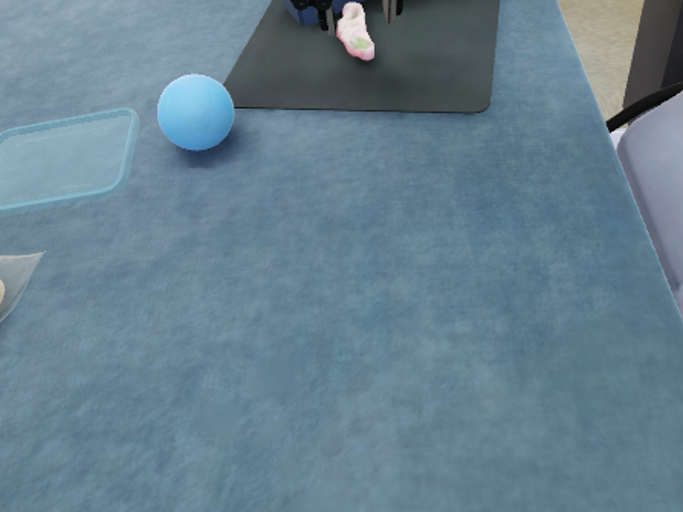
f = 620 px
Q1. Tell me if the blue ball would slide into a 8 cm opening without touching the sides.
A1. yes

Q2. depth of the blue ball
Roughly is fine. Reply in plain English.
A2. I'd estimate 49 cm.

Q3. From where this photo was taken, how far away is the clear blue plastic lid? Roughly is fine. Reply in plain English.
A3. Depth: 52 cm.

